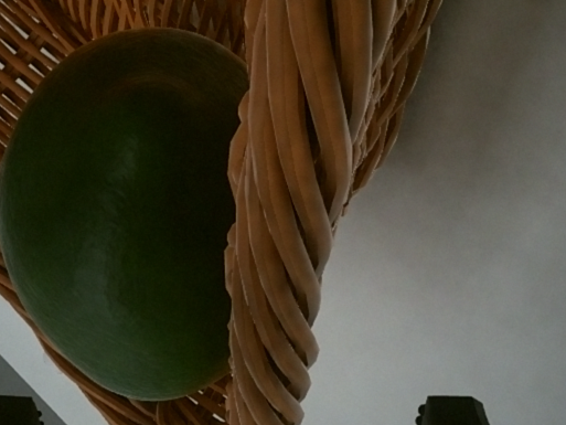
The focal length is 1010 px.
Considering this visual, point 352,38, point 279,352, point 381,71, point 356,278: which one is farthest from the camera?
point 356,278

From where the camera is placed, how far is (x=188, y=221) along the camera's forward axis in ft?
0.518

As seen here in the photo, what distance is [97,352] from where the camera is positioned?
173mm

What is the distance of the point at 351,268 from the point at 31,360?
0.459 m

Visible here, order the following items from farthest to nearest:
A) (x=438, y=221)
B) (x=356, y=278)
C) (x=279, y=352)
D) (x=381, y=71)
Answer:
(x=356, y=278) → (x=438, y=221) → (x=381, y=71) → (x=279, y=352)

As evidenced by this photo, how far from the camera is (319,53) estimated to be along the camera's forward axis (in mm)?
79

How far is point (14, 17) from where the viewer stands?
0.871 feet

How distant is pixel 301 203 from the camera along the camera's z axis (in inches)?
3.85

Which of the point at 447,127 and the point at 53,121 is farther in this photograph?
the point at 447,127

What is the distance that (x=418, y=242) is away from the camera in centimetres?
23.6

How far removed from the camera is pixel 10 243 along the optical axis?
0.554ft

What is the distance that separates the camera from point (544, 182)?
7.53 inches

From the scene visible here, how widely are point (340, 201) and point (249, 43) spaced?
2.0cm

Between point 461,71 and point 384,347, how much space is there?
0.112 metres

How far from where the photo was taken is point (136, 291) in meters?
0.159

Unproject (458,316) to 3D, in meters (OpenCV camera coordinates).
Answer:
(0.042, 0.025, 0.243)

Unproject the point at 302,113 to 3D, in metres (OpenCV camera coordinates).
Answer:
(0.002, -0.009, 0.087)

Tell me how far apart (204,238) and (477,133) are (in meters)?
0.065

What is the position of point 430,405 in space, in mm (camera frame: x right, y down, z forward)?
(18, 23, 120)

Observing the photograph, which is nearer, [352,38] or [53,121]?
[352,38]

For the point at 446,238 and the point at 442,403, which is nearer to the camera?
the point at 442,403

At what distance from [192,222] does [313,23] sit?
85 millimetres
